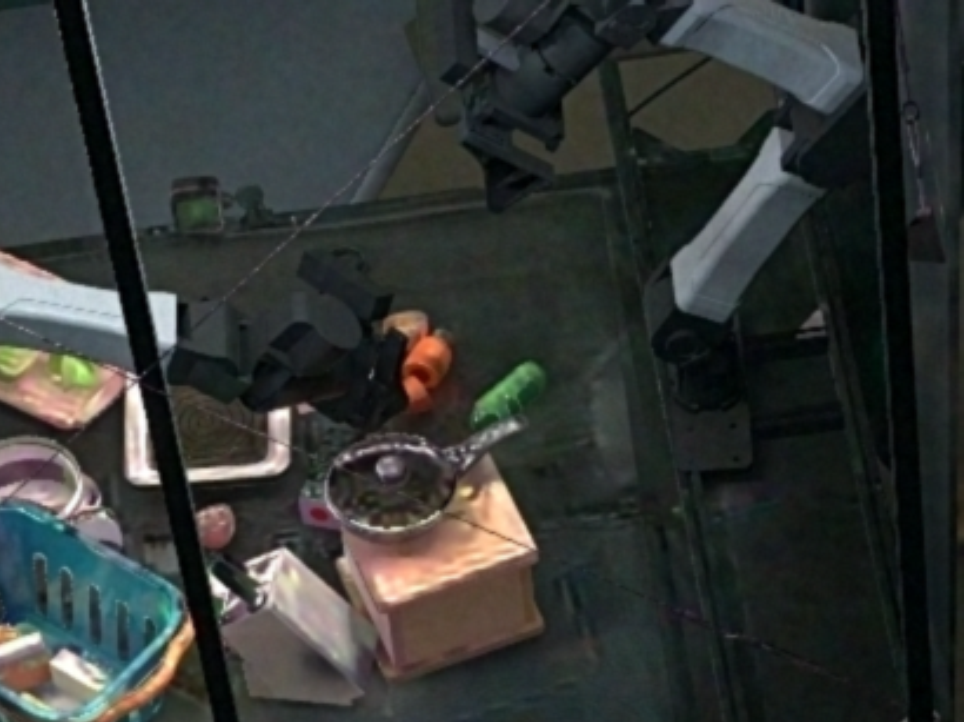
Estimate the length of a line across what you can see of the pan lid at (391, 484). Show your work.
Actual size ~ 11.3 cm
Endpoints: (327, 484), (455, 484)
Apparent size = 455 - 327 = 128 px
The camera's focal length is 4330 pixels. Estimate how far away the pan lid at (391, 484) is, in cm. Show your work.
Depth = focal length * actual size / apparent size = 4330 * 11.3 / 128 = 382.3 cm
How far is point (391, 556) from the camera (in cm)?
381.2
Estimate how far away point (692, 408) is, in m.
3.993
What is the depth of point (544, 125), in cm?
370.3
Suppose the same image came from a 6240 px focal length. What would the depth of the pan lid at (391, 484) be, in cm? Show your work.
Depth = focal length * actual size / apparent size = 6240 * 11.3 / 128 = 550.9 cm
